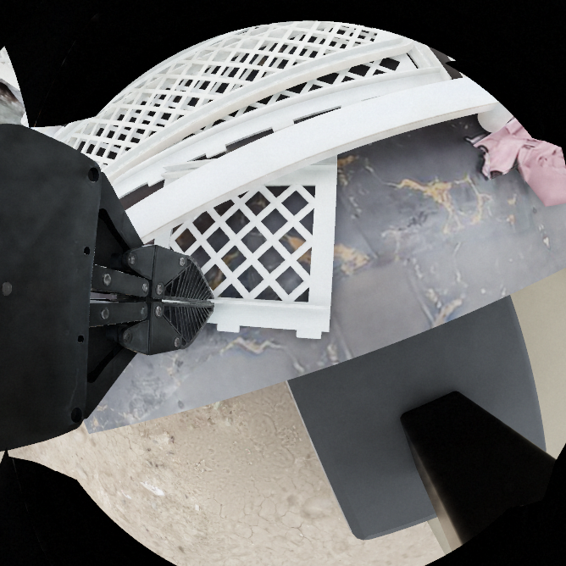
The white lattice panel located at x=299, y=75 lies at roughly 19 centimeters from the camera.
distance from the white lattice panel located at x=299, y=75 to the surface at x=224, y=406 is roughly 96 centimeters
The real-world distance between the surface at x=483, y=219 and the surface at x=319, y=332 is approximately 13 centimeters.
